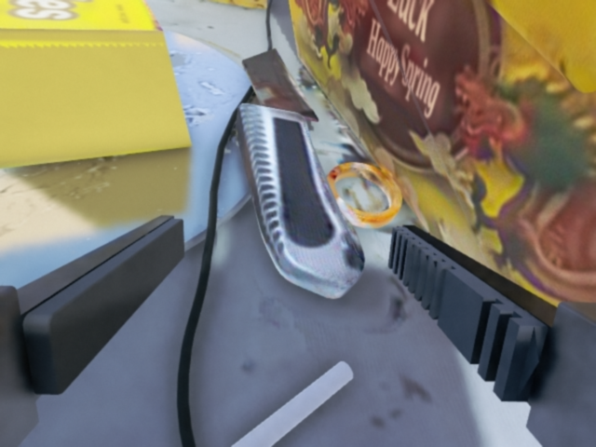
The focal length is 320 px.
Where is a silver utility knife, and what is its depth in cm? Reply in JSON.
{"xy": [287, 177], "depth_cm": 16.3}
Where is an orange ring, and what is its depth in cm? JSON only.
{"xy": [359, 168], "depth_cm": 20.0}
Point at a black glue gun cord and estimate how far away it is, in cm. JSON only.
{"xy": [182, 394], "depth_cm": 11.1}
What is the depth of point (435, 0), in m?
0.12
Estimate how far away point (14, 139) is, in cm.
14.7
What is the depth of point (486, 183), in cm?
13.2
